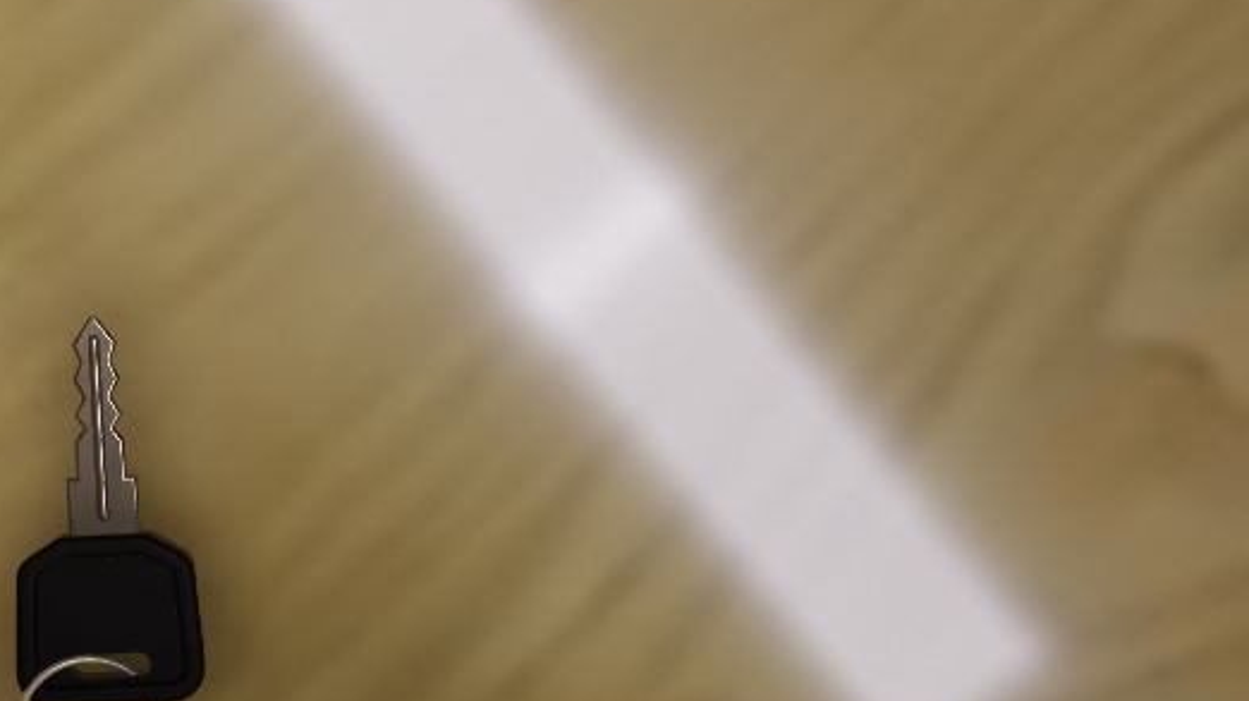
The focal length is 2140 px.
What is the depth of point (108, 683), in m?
0.243
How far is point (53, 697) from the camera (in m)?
0.242
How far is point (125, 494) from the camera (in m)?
0.241
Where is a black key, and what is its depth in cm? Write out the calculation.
Location: (80, 604)
Edge pixels: (31, 554), (193, 556)
Span in the image = √((193 − 31)² + (556 − 554)²) = 162 px
True span ≈ 1.8 cm
Depth = focal length × true span ÷ span in the image = 2140 × 1.8 ÷ 162 = 23.8 cm
